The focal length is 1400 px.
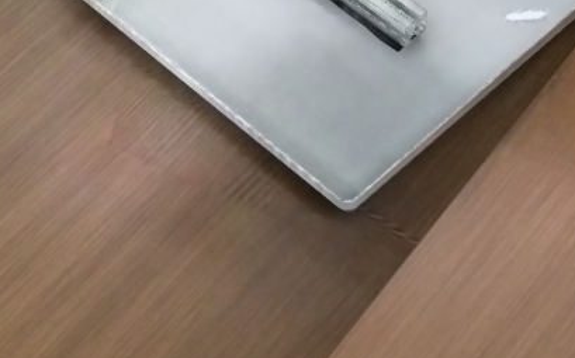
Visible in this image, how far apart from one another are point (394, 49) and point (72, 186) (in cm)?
21.6

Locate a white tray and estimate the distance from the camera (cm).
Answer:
[257,58], 87.2 cm

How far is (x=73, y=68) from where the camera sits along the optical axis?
34.44 inches

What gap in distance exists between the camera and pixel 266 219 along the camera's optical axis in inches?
31.82

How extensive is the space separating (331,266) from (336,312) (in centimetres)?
3.0

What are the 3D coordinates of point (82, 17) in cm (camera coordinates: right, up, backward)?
(-13.1, 10.3, -89.8)

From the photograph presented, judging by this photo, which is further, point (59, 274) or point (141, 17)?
point (141, 17)

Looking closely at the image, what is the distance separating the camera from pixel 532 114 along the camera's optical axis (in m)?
0.709

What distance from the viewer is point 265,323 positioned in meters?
0.770

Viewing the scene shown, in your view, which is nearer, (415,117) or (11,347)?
(11,347)

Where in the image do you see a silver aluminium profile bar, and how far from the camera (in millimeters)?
(356, 2), 884 millimeters

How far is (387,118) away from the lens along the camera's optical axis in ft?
2.768

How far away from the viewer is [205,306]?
777 millimetres

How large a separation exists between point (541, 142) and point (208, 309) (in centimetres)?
20.8

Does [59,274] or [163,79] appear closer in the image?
[59,274]

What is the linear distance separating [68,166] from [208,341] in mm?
146

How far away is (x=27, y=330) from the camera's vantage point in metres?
0.772

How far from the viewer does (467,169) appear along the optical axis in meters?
0.824

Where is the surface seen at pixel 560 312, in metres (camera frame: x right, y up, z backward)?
(0.125, -0.061, -0.639)
